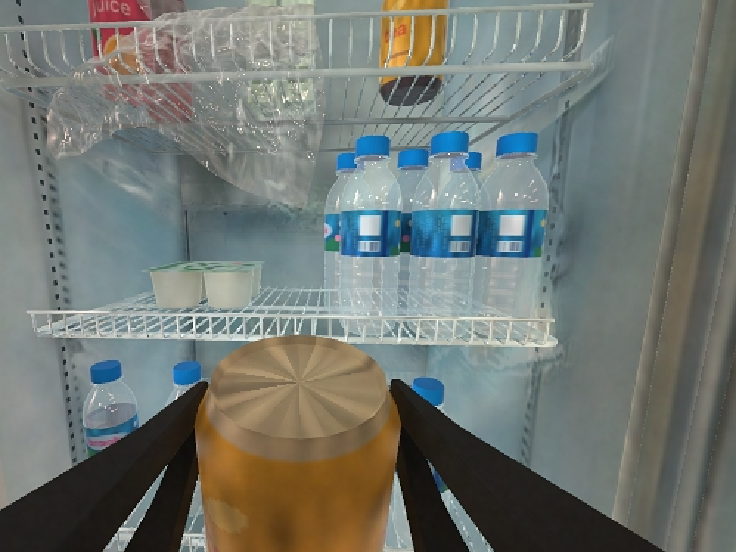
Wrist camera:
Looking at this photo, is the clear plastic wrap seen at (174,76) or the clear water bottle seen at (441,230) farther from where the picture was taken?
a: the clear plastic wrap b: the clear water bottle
b
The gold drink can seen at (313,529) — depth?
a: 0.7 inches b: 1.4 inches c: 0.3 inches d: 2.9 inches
d
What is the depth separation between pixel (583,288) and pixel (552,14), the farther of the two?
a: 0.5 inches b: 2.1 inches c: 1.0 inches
b
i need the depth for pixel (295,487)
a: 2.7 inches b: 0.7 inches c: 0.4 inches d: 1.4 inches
a
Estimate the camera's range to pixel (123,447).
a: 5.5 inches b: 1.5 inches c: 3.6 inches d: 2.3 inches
d
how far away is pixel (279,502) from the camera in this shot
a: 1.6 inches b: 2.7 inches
b
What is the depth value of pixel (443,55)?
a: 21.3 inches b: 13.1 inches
b
